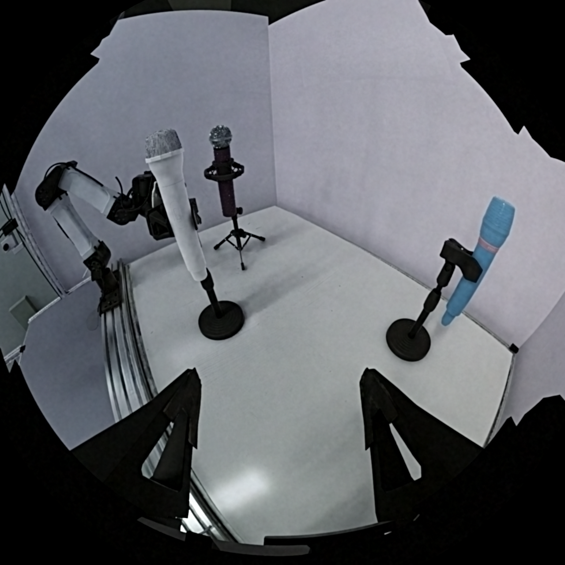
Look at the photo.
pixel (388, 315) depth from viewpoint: 474 mm
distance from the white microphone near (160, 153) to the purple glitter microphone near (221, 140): 235 mm
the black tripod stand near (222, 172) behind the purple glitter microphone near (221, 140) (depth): 59 mm
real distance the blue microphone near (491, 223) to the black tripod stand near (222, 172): 502 mm
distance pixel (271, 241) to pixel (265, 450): 627 mm
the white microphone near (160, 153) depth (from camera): 188 mm
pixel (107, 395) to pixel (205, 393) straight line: 243 mm
